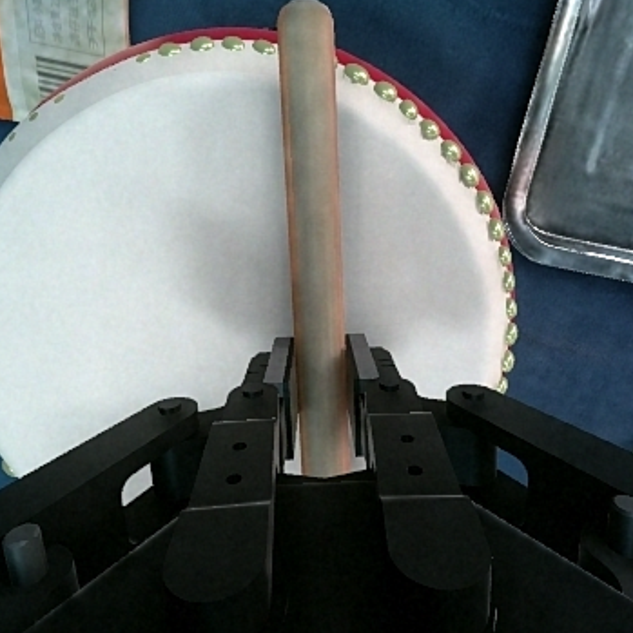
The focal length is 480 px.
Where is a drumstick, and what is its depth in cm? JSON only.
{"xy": [312, 300], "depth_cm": 13.9}
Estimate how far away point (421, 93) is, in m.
0.270
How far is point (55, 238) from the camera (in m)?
0.161
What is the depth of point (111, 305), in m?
0.165
